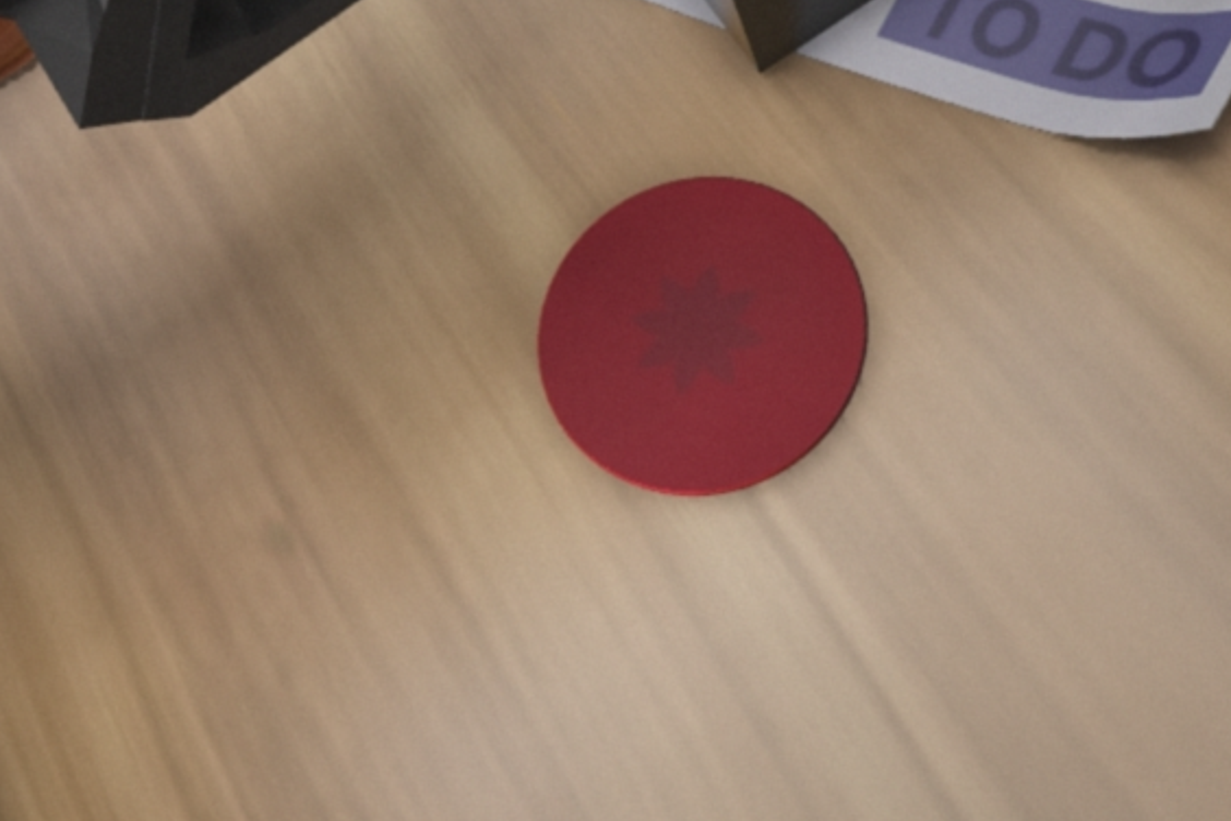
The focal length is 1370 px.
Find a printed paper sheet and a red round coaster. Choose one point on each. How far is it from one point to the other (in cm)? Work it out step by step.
Printed paper sheet: pixel (1092, 18), depth ≈ 36.7 cm
Red round coaster: pixel (675, 337), depth ≈ 37.2 cm
Offset in the image plane ≈ 14.1 cm
Depth offset = 37.2 − 36.7 = 0.5 cm
Straight-line distance = √(offset in the image plane² + depth offset²) = √(14.1² + 0.5²) = 14.1 cm
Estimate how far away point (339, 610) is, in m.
0.378
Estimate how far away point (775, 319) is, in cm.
36.5
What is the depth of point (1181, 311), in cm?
33.9
